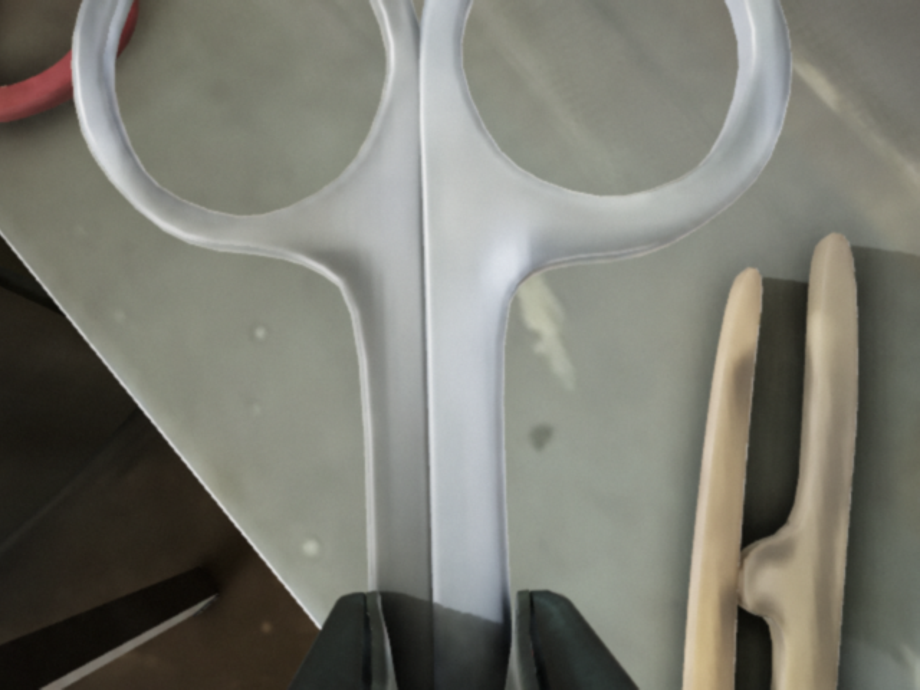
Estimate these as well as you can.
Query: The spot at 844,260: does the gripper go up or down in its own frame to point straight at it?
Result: Go down.
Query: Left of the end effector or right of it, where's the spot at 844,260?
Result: Pretty sure it's right.
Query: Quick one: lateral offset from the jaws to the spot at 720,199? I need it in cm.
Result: About 2.3cm right.
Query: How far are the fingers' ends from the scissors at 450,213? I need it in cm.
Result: 3.7cm in a straight line.
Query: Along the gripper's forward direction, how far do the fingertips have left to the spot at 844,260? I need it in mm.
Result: 98mm or so.
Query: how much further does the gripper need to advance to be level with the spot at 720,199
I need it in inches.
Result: That'd be 0.8in.
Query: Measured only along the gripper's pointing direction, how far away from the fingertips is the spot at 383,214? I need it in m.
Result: Around 0.020m to go.
